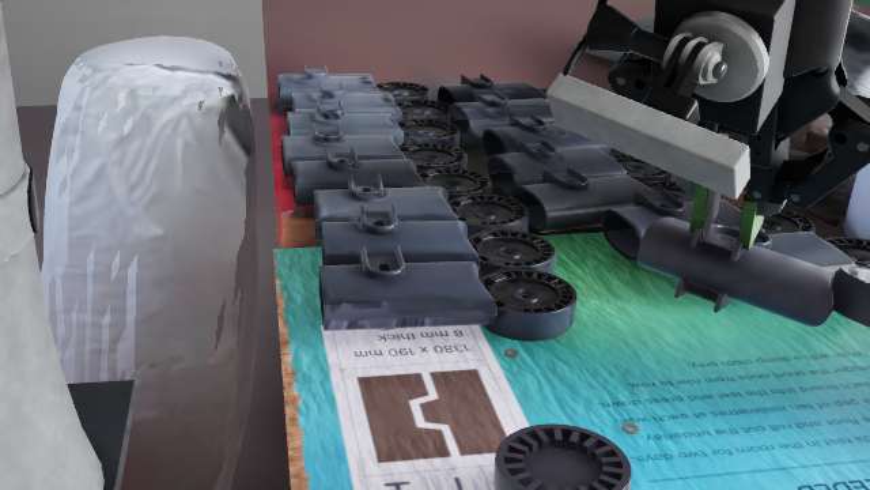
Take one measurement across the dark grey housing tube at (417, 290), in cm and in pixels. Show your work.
Actual size ≈ 16.3 cm
Edge pixels: (319, 285), (576, 299)
Apparent size = √((576 − 319)² + (299 − 285)²) = 257 px
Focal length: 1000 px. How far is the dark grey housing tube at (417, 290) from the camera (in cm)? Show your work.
Distance = focal length × actual size / apparent size = 1000 × 16.3 / 257 = 63.4 cm
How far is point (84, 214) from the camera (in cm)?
110.4
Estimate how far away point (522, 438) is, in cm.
47.1
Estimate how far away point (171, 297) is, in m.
1.096
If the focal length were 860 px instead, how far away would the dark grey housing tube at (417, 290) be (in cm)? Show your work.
Distance = focal length × actual size / apparent size = 860 × 16.3 / 257 = 54.5 cm
